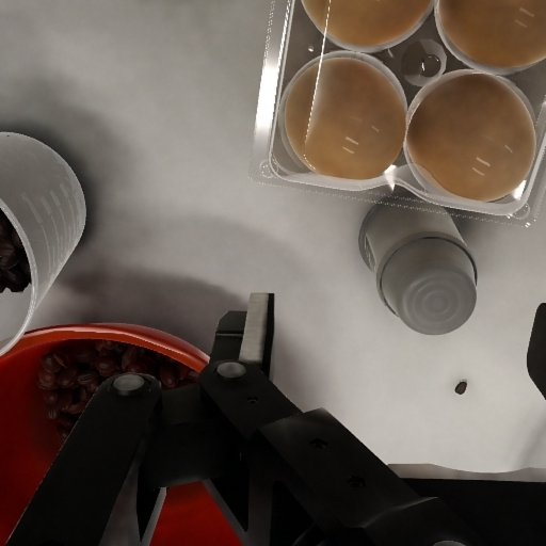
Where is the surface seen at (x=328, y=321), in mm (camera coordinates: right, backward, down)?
(28, -305, 24)

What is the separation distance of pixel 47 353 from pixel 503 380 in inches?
8.97

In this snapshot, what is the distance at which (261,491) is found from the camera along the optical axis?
0.098m

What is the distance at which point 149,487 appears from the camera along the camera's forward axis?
0.114m

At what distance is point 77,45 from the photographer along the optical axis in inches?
10.25

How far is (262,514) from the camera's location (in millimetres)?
99

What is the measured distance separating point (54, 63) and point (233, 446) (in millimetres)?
210

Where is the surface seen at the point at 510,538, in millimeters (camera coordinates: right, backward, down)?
(33, -85, 37)

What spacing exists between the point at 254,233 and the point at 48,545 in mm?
218

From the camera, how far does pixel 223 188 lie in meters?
0.281

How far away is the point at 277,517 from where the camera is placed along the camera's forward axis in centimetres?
9.7

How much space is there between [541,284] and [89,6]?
237 mm

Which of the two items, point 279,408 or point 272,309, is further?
point 272,309

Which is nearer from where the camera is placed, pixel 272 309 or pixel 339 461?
pixel 339 461

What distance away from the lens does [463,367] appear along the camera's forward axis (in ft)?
1.020

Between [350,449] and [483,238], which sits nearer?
[350,449]

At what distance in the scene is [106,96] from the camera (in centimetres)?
26.8
